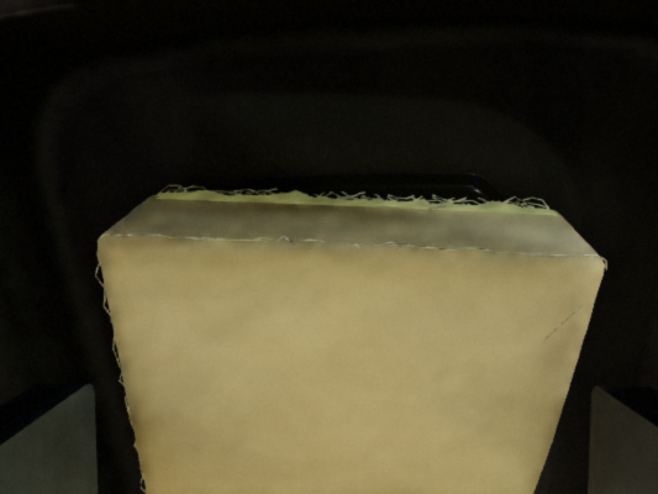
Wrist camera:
The point at (16, 374) lies at roughly 89 mm from the camera.
The yellow sponge at pixel (242, 351) lies at roughly 72 mm from the camera.
The point at (357, 416) lies at roughly 76 mm from the camera.
The point at (421, 100) lies at roughly 79 mm from the camera.
The point at (303, 169) lies at roughly 85 mm from the camera.
The point at (472, 99) lies at roughly 78 mm from the camera.
